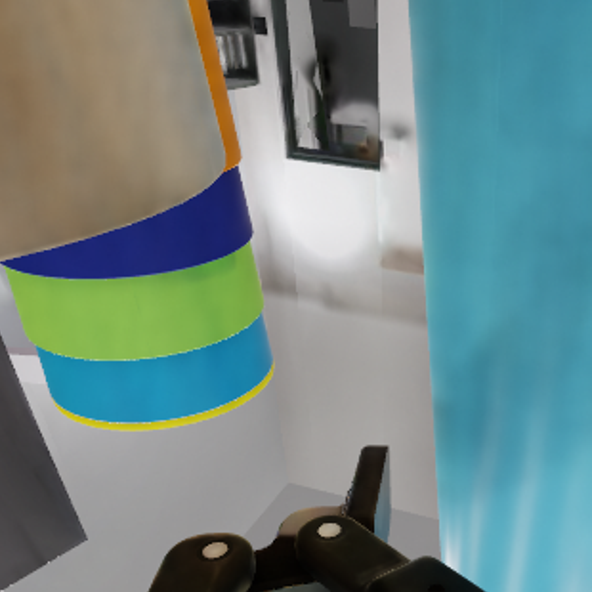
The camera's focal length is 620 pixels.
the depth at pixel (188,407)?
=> Approximately 25.1 cm.
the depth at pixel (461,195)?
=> Approximately 9.9 cm.
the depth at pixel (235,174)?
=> Approximately 25.6 cm.
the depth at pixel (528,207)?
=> Approximately 8.9 cm.
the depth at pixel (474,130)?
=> Approximately 9.3 cm.
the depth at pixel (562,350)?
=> Approximately 9.3 cm.
